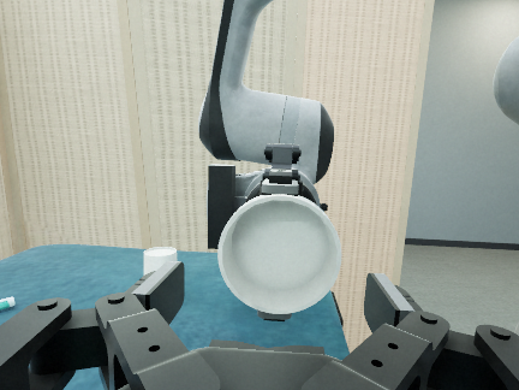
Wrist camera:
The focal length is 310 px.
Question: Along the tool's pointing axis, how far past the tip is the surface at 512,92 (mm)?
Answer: 214

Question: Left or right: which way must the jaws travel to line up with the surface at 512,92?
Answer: right

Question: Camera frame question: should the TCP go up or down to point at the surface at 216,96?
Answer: up

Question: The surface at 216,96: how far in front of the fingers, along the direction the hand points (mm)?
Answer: 252

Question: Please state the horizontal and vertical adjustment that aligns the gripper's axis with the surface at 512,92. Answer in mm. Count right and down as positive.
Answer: (246, -126)

